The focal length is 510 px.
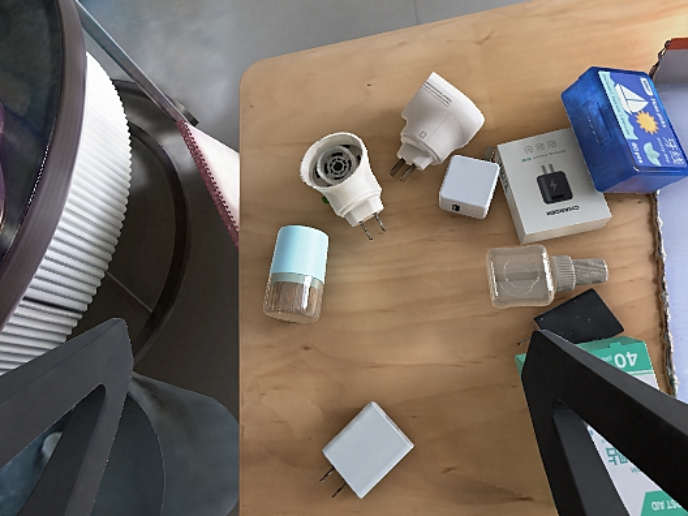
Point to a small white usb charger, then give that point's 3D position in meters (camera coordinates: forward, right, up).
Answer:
(471, 198), at (0.381, 0.091, 0.044)

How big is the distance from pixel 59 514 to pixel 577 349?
10.0cm

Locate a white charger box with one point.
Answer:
(546,164)

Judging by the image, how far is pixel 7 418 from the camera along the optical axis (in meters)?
0.070

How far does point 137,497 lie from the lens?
2.485 feet

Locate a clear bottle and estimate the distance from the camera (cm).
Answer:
(537, 278), 35.6 cm

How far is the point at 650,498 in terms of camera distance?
31.2 cm

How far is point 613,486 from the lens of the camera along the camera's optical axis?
99 mm

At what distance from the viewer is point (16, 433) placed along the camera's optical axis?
72 mm

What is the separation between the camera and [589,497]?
9.7cm

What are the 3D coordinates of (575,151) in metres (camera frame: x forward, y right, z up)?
(0.377, 0.163, 0.077)

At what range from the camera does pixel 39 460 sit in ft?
1.972

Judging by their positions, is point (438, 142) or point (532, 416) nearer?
point (532, 416)

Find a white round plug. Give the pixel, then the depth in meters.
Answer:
(345, 164), 0.400 meters

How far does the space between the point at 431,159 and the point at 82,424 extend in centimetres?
33.8

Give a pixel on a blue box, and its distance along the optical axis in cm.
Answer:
(637, 124), 35.5 cm

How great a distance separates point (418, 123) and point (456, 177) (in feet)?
0.165

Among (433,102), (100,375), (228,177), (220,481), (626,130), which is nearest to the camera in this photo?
(100,375)

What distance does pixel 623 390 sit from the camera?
84 millimetres

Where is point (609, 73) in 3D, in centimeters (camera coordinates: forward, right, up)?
(36.4, 18.1, 12.9)

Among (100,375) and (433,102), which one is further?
(433,102)

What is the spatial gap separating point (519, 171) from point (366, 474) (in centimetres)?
23.7

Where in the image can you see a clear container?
(304, 248)
